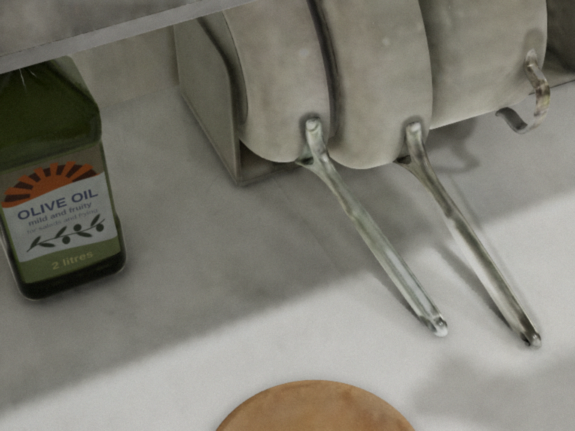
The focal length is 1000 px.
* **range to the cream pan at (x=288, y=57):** 88.1 cm
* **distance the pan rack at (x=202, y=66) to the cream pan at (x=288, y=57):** 17.0 cm
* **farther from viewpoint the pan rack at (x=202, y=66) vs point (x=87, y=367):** the pan rack at (x=202, y=66)
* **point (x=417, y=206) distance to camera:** 102.1 cm
